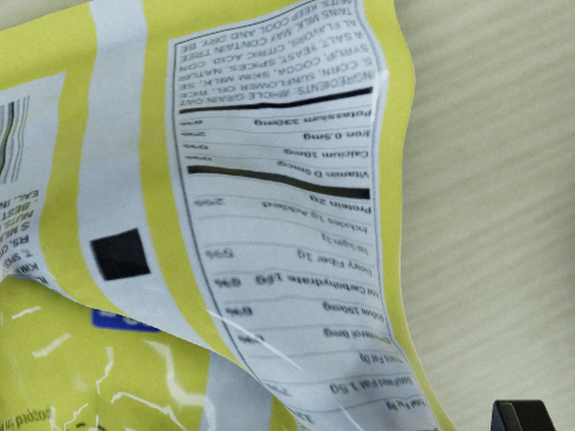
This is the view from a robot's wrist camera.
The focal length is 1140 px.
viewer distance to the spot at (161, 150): 20.7cm
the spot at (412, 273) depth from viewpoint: 27.5cm
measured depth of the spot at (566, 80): 25.7cm
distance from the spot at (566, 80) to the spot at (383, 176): 6.1cm
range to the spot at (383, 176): 22.2cm
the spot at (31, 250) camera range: 20.1cm
